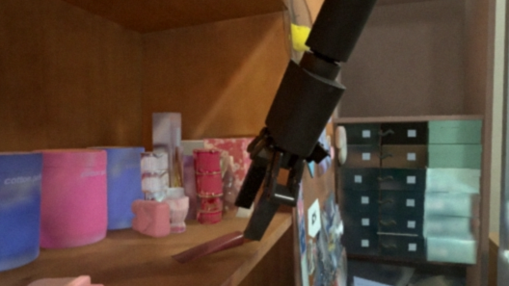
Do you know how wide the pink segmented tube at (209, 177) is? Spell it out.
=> forty-two millimetres
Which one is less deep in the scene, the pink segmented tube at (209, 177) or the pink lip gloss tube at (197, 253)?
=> the pink lip gloss tube
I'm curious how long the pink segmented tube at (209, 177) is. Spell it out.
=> one hundred twenty millimetres
